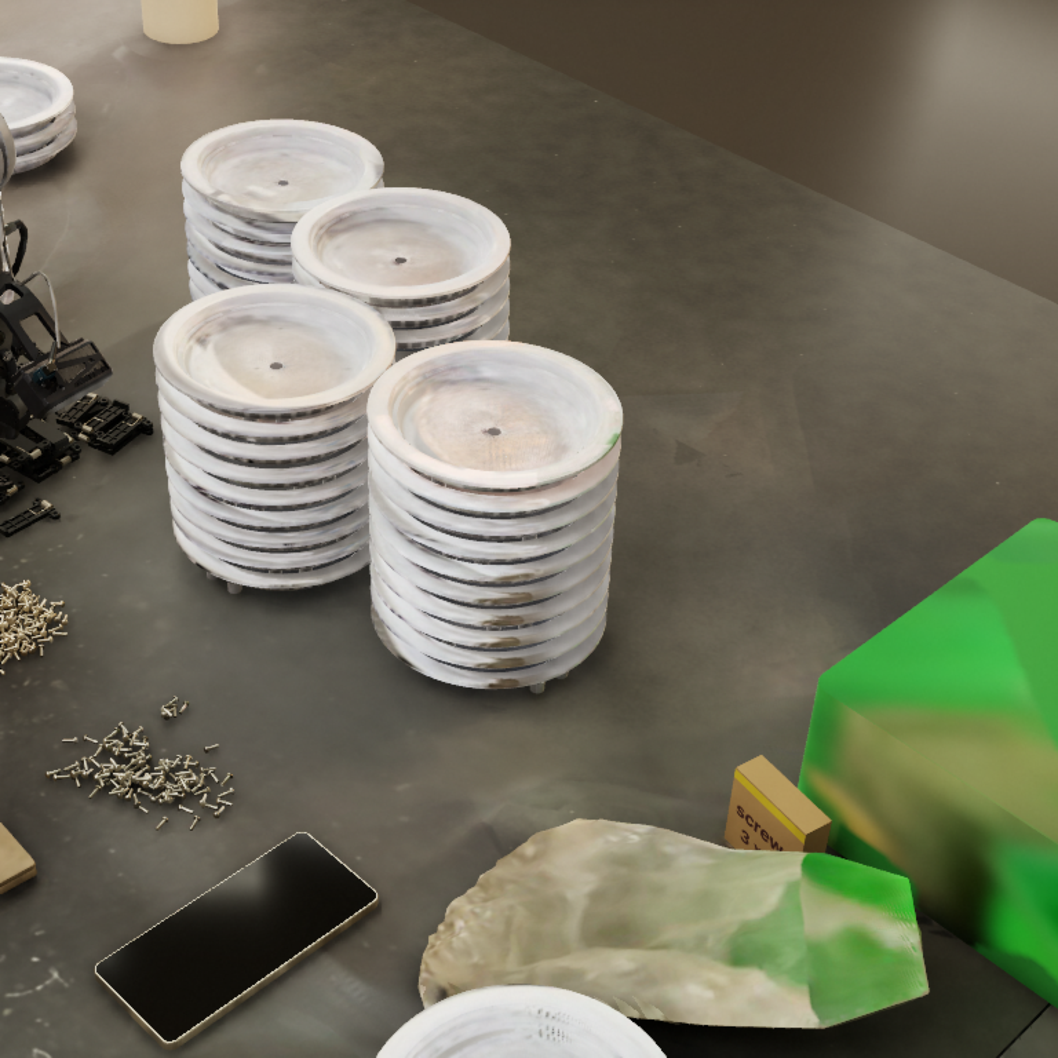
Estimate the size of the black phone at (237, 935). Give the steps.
True size ≈ 16.9 cm
Edge pixels: (127, 1012), (342, 862)
Apparent size = √((342 - 127)² + (1012 - 862)²) = 262 px
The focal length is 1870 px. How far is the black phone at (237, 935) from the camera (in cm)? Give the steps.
Depth = focal length · true size / apparent size = 1870 · 16.9 / 262 = 120.6 cm
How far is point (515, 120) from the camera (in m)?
2.107
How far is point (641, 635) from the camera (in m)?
1.430
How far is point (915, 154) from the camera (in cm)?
209.1
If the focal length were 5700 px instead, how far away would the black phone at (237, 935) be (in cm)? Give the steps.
Depth = focal length · true size / apparent size = 5700 · 16.9 / 262 = 367.7 cm
